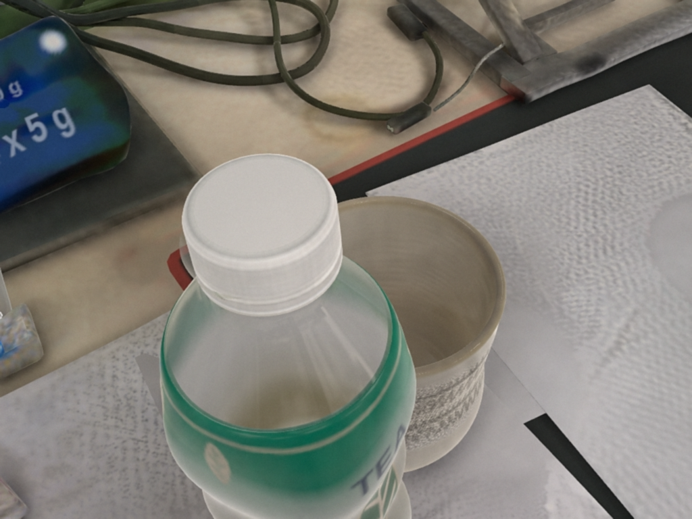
[INFO] 3D distance between the spot at pixel 36,53 and the spot at pixel 233,436: 36.2cm
[INFO] camera-to-grey metal laptop stand @ 536,78 distance: 52.1cm
[INFO] depth order the spot at pixel 565,277 vs the spot at pixel 413,26 - farther: the spot at pixel 413,26
[INFO] the grey metal laptop stand @ 536,78 ↔ the spot at pixel 67,394 distance: 34.4cm
[INFO] the spot at pixel 573,86 distance from viewpoint: 53.3cm
[INFO] depth of the spot at pixel 233,436: 17.1cm
